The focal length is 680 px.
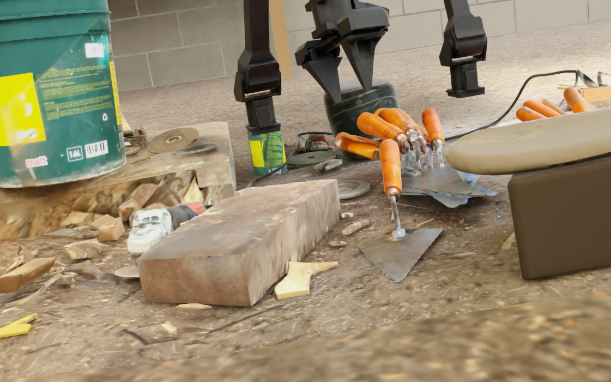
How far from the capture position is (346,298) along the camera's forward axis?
0.806m

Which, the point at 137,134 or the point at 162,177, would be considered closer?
the point at 162,177

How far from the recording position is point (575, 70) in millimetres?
1648

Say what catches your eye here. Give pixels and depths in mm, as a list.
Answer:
- orange handled steel trowel (407, 243): 944 mm
- light orange rectangular block (594, 100): 1637 mm
- green plastic bucket (28, 139): 1198 mm
- brown rectangular block (184, 269): 840 mm

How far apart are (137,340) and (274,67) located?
2.261 ft

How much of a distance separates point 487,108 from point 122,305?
134.0 cm

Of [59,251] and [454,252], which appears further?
[59,251]

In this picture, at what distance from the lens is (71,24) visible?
1.190 metres

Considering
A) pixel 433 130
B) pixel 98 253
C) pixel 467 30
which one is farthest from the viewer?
pixel 467 30

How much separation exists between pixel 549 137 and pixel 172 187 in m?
0.724

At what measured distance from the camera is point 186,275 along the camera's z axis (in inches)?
33.12

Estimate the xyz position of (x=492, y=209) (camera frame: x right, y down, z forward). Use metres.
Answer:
(0.285, 0.028, 1.030)

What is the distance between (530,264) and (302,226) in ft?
1.095

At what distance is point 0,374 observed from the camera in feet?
2.409

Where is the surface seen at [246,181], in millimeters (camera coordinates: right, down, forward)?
(-134, -22, 1525)

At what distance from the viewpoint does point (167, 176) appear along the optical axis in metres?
1.295

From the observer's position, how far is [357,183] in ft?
4.150

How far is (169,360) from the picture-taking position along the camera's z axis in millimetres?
725
